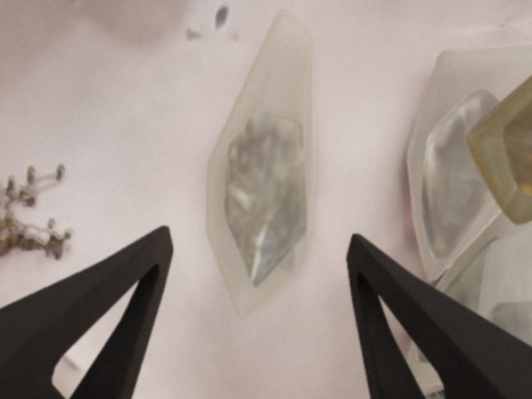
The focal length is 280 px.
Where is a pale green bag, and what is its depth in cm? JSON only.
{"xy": [264, 204], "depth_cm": 14.7}
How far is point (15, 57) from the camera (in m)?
0.174
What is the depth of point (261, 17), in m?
0.171
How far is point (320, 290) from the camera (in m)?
0.182
